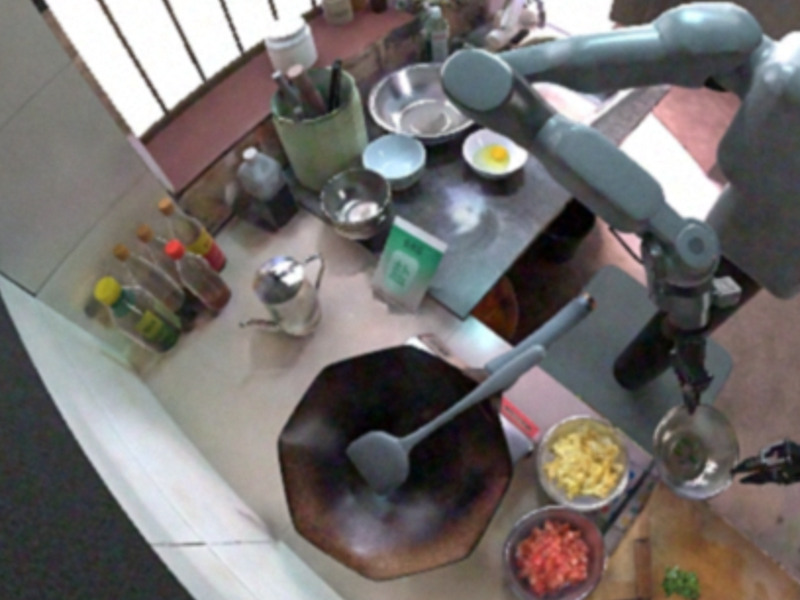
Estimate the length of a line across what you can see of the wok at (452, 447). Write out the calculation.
Actual size ~ 28.4 cm
Opposite edges: (426, 351), (479, 542)
Size in the image = sqrt((479 - 426)**2 + (542 - 351)**2) = 198 px
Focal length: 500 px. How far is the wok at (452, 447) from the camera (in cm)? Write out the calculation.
Distance = focal length * actual size / size in the image = 500 * 28.4 / 198 = 71.7 cm
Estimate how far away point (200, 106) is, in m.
0.973
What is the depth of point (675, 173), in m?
2.026
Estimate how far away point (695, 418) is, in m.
0.797
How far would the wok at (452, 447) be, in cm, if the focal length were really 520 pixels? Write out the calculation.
Distance = focal length * actual size / size in the image = 520 * 28.4 / 198 = 74.6 cm
